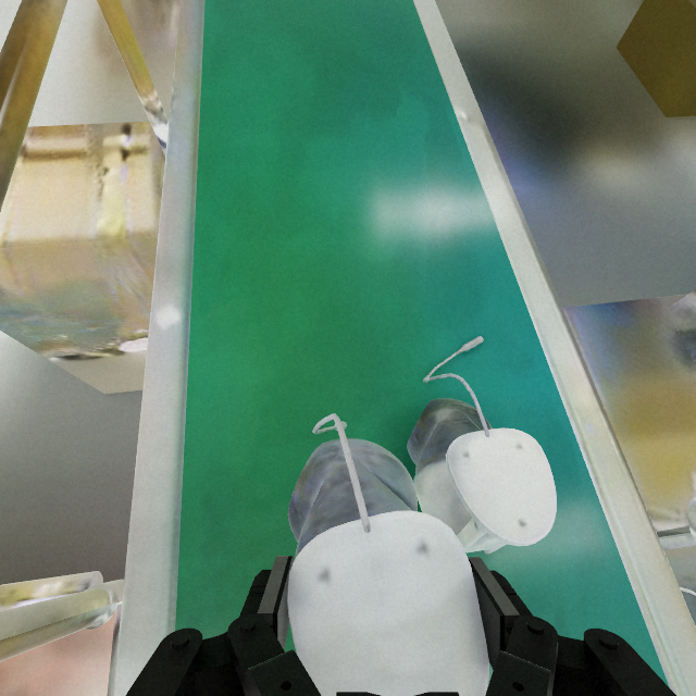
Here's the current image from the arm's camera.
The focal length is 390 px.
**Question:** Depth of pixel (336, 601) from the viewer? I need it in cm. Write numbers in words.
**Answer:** Fifteen centimetres.

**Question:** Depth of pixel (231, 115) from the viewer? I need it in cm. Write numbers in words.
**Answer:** Sixty-four centimetres.

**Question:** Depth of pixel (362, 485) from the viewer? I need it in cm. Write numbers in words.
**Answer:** Twenty-two centimetres.

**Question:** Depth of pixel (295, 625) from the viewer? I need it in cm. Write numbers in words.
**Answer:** Fourteen centimetres.

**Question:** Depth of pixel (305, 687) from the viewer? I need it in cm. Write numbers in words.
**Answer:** Nine centimetres.

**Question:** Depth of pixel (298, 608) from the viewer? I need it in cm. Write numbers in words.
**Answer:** Fourteen centimetres.

